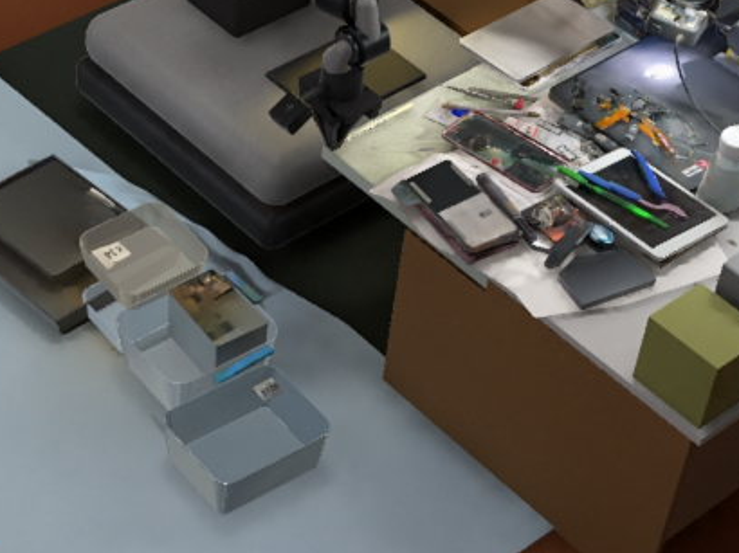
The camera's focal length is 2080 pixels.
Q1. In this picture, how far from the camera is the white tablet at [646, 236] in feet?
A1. 8.8

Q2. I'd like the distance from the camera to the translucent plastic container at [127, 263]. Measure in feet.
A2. 9.9

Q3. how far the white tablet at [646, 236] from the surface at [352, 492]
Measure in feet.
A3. 1.7

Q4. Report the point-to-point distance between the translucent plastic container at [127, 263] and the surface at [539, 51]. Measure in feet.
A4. 2.2

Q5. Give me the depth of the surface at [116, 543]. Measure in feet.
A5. 8.9

